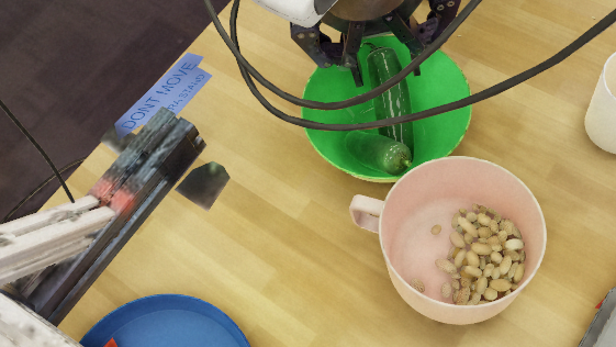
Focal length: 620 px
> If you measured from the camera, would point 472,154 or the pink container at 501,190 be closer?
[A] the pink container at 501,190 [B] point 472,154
[A]
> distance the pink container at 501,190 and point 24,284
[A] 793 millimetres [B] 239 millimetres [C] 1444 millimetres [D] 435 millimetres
[D]
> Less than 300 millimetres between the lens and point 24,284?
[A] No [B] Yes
[A]
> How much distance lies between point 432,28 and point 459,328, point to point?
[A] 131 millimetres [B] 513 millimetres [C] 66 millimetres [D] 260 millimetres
[D]
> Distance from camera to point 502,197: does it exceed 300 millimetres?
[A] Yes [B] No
[A]
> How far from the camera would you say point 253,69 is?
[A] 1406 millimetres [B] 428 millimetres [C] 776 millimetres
[B]
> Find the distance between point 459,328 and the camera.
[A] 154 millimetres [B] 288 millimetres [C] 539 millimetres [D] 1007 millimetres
[C]
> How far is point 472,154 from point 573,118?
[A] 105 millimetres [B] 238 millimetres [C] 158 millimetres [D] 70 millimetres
[A]
